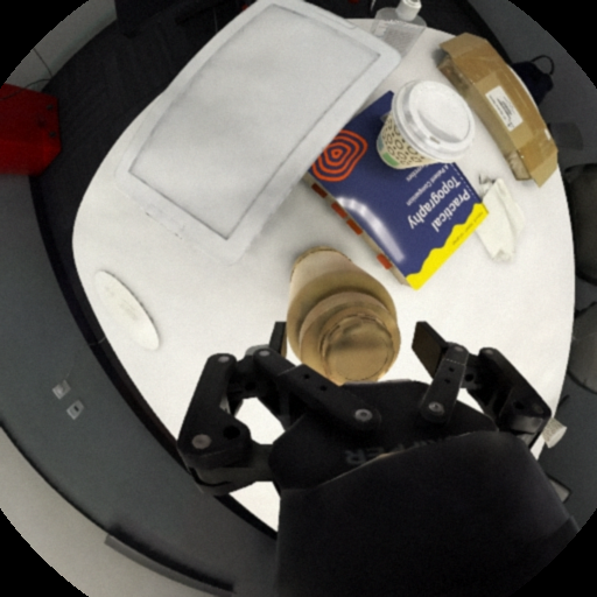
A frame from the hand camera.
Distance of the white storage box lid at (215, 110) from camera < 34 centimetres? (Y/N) Y
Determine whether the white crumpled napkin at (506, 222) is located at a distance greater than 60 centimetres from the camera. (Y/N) N
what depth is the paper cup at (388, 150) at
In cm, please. From the viewpoint of this photo, the paper cup at (388, 150) is 24.6 centimetres away.
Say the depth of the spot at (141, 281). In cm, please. The estimated depth of the spot at (141, 281) from the camera is 38.6 centimetres.
